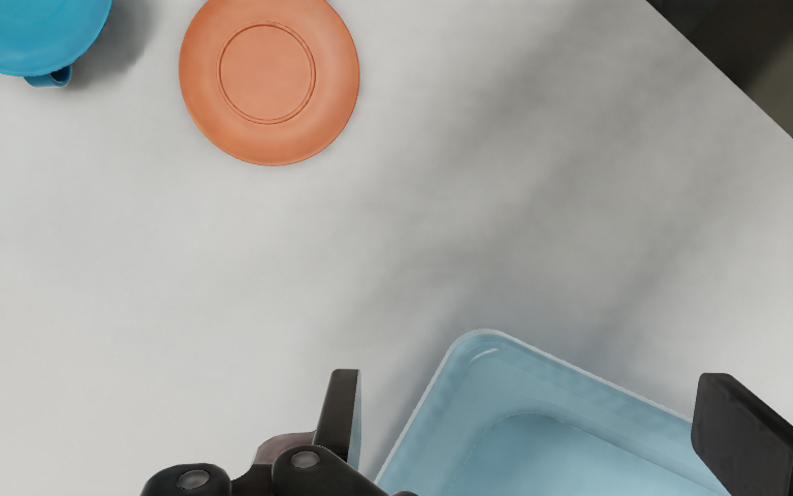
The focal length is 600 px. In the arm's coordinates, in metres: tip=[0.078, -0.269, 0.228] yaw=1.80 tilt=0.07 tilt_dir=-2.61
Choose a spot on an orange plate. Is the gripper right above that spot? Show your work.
Orange plate: at (277, 52)
Going straight down, the gripper lands at: (462, 254)
Gap right in the image ≈ -0.101 m
Gap up in the image ≈ 0.108 m
Image right, in the arm's axes = (cos(yaw), sin(yaw)) = (cos(1.80), sin(1.80)) = (-0.227, 0.974)
Image up, in the arm's axes = (-sin(yaw), cos(yaw)) = (-0.974, -0.227)
Move = gap right × image right + gap up × image up = -0.101 × (-0.227, 0.974) + 0.108 × (-0.974, -0.227) = (-0.082, -0.123) m
New position = tip + move = (0.078, -0.269) + (-0.082, -0.123) = (-0.004, -0.392) m
Distance to move = √((-0.082)² + (-0.123)²) = 0.148 m
Lined up (within 0.02 m)? 0.148 ≥ 0.02, so no
